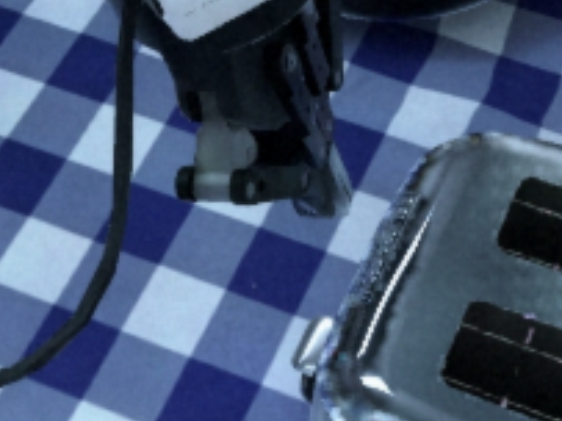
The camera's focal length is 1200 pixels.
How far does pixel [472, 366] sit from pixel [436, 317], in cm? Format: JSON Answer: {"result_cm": 6.1}
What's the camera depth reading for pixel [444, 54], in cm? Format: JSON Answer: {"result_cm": 73.1}
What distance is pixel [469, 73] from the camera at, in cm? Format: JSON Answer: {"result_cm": 72.2}
